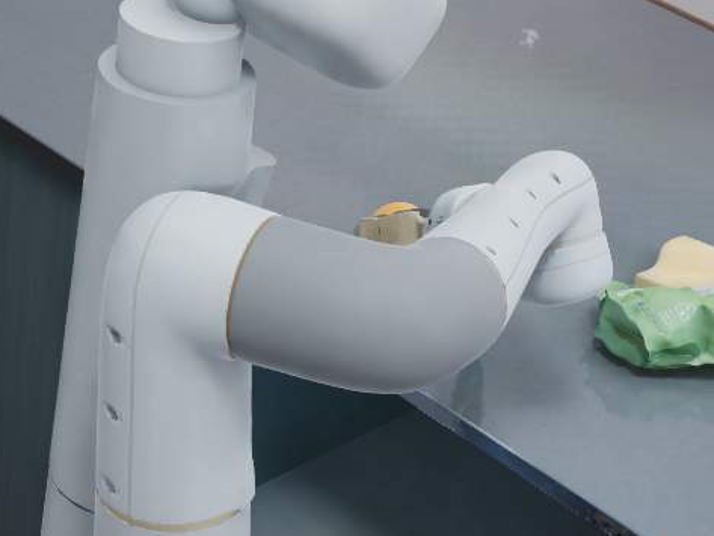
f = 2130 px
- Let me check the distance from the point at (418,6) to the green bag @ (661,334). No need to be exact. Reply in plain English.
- Best guess: 54 centimeters.
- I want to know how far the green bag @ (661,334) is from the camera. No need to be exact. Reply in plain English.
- Close to 193 centimeters.
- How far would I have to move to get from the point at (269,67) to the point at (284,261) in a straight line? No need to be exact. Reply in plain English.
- It comes to 104 centimeters.
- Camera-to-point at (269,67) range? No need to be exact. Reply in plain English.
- About 240 centimeters from the camera.
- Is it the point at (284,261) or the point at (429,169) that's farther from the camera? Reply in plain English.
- I think the point at (429,169).
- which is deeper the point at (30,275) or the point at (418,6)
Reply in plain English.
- The point at (30,275) sits farther back.
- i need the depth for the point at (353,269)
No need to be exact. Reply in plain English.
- Around 138 centimeters.
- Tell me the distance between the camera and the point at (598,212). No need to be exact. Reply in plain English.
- Close to 172 centimeters.
